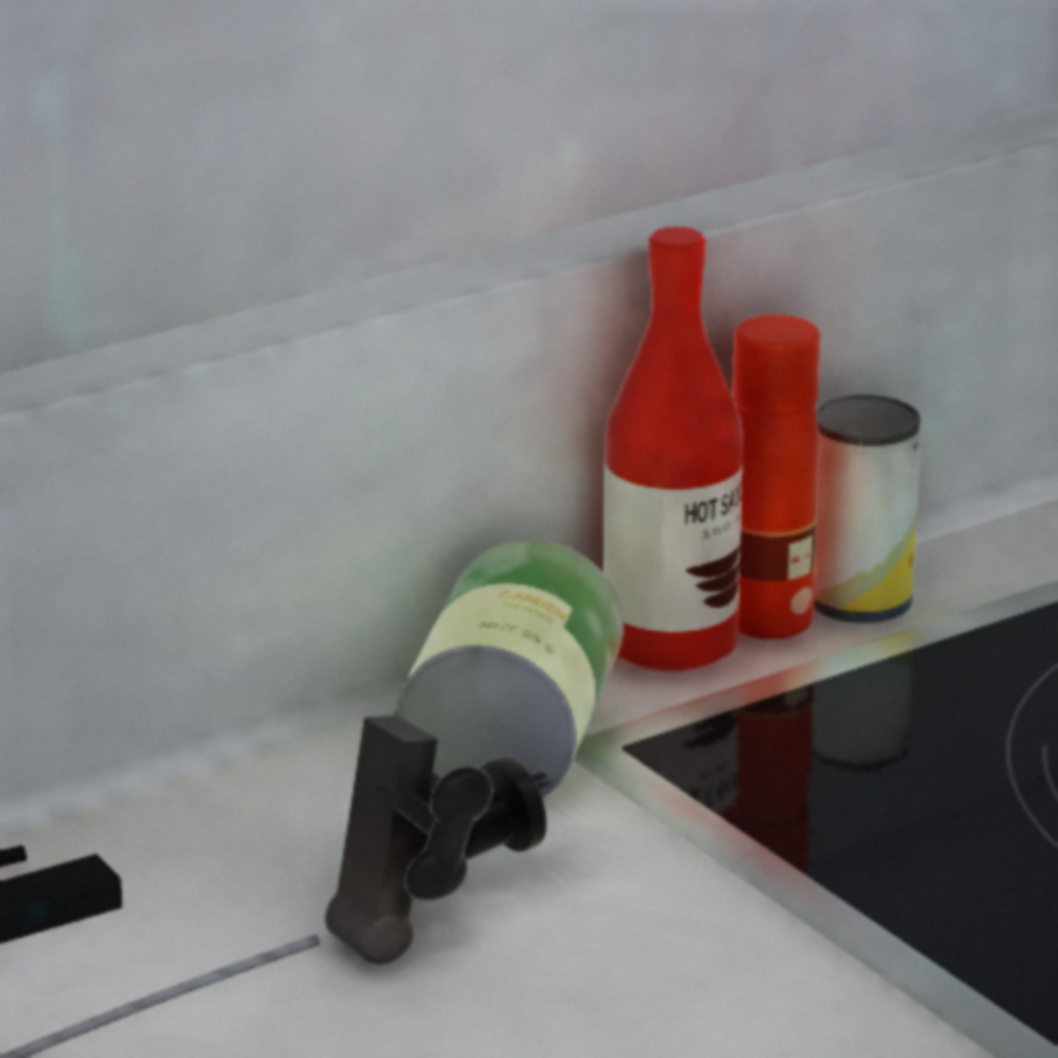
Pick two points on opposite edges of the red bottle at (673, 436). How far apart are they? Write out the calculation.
Actual size ≈ 11.0 cm
Edges: (668, 671), (679, 227)
Size in the image = √((679 - 668)² + (671 - 227)²) = 444 px
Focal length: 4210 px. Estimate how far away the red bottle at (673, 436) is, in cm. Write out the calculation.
Depth = focal length · actual size / size in the image = 4210 · 11.0 / 444 = 104.3 cm
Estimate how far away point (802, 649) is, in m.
1.032
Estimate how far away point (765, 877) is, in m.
0.925
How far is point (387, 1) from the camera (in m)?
0.960
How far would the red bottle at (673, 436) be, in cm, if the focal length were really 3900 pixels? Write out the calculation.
Depth = focal length · actual size / size in the image = 3900 · 11.0 / 444 = 96.6 cm
